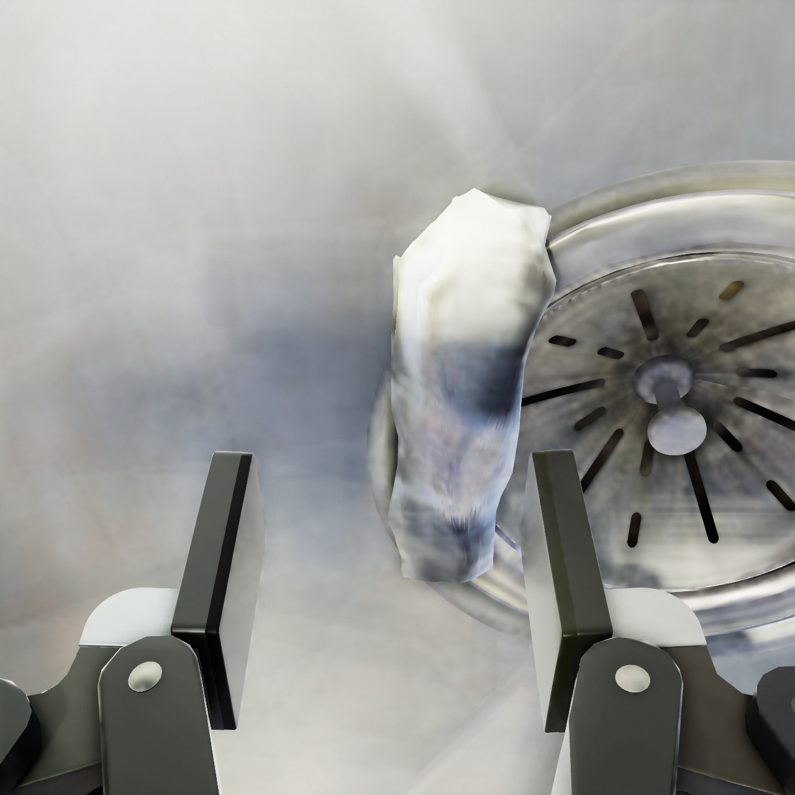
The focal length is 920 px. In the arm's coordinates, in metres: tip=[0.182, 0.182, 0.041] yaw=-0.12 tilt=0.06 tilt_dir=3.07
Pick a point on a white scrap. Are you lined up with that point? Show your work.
White scrap: pixel (440, 397)
Where the gripper would land: (402, 403)
Gap right in the image: about 0.007 m
Gap up in the image: about 0.007 m
Image right, in the arm's axes = (cos(yaw), sin(yaw)) = (cos(-0.12), sin(-0.12)) = (0.993, -0.120)
Image up, in the arm's axes = (-sin(yaw), cos(yaw)) = (0.120, 0.993)
Move = gap right * image right + gap up * image up = 0.007 * (0.993, -0.120) + 0.007 * (0.120, 0.993) = (0.008, 0.006) m
Target = tip + move = (0.182, 0.182) + (0.008, 0.006) = (0.190, 0.188) m
Length of the move = sqrt(0.008^2 + 0.006^2) = 0.010 m
Lined up (within 0.02 m)? 0.010 < 0.02, so yes
